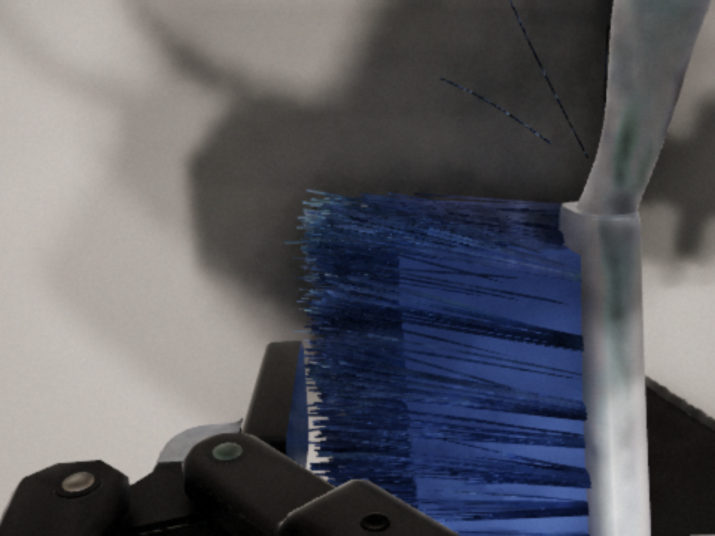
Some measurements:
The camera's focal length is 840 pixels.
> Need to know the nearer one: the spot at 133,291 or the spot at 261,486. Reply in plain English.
It's the spot at 261,486.
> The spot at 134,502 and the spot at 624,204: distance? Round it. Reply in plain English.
It's about 11 centimeters.
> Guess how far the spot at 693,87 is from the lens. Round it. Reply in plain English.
I'd estimate 19 centimeters.
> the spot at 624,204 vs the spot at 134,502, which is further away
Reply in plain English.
The spot at 624,204 lies farther out.
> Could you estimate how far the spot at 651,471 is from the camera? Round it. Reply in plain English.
Roughly 21 centimeters.
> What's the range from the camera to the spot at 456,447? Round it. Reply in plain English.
Estimated at 17 centimeters.
